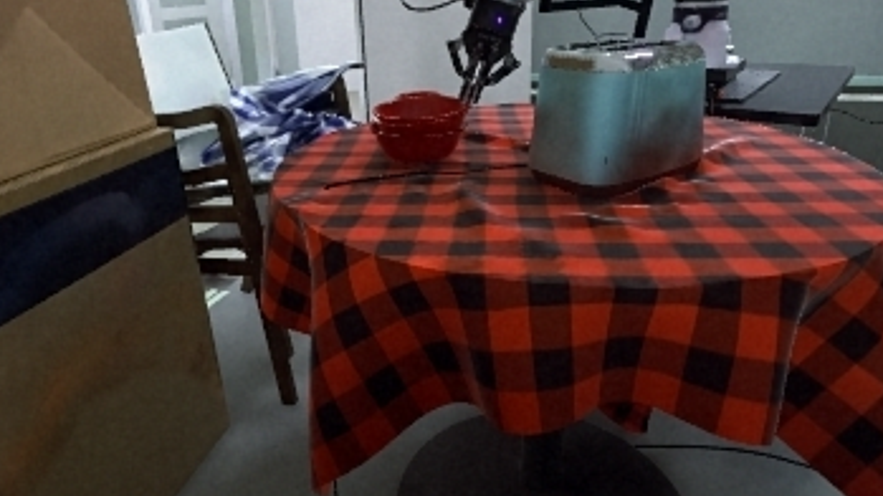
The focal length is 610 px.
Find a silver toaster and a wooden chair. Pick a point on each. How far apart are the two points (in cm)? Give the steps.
Silver toaster: at (628, 127), depth ≈ 76.8 cm
Wooden chair: at (249, 284), depth ≈ 215.9 cm
Offset across the image ≈ 91.8 cm
Depth offset = 215.9 − 76.8 = 139.1 cm
Total distance = √(offset across the image² + depth offset²) = √(91.8² + 139.1²) = 166.7 cm
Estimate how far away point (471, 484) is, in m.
1.247
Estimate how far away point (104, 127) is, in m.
1.126
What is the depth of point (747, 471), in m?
1.315
